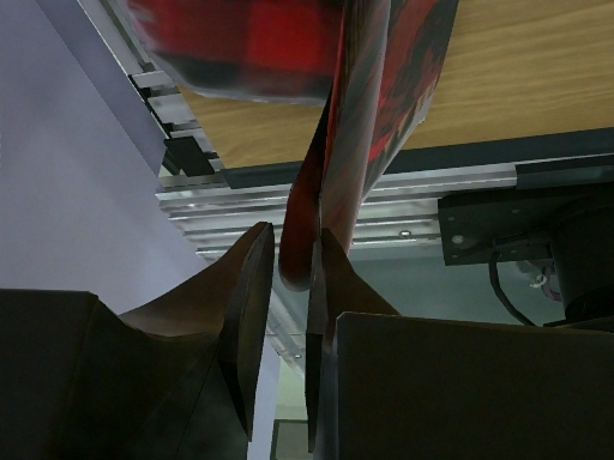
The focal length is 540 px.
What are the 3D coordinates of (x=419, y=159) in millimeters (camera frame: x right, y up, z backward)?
(69, 43, -333)

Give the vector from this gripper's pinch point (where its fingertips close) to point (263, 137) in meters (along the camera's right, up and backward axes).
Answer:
(-0.026, 0.053, -0.186)

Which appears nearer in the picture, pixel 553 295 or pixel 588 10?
pixel 588 10

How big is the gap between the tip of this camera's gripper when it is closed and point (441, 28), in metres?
0.134

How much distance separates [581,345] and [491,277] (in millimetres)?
335

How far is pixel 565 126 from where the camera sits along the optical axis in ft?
0.985

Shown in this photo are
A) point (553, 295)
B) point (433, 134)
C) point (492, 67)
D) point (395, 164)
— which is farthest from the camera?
point (553, 295)

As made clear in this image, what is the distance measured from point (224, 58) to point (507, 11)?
13.4 centimetres

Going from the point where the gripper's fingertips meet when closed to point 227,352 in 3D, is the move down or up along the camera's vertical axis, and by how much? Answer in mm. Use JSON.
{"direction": "down", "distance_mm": 21}

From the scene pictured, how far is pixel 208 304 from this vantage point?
8.5cm

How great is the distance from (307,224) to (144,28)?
0.177m

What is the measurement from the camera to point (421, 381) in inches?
1.26

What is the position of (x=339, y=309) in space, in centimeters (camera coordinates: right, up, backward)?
(0.5, -1.3, -8.7)

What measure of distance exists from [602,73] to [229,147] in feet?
0.687

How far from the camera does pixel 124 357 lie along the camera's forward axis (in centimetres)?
3.9

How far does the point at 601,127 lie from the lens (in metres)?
0.299

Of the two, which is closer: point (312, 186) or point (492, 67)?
point (312, 186)

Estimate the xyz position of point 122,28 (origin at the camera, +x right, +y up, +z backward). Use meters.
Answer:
(-0.102, 0.112, -0.302)

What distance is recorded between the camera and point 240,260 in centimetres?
11.1

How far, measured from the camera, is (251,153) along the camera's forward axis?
343mm

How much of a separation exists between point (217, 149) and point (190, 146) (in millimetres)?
31

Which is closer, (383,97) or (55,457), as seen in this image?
(55,457)

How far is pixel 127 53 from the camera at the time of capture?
1.006ft

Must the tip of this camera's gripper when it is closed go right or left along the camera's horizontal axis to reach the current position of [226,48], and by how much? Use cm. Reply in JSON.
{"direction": "left", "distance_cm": 3.8}

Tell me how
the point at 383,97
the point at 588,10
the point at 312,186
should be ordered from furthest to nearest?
the point at 588,10, the point at 383,97, the point at 312,186

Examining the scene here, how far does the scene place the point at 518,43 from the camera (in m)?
0.259

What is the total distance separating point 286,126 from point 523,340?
295 millimetres
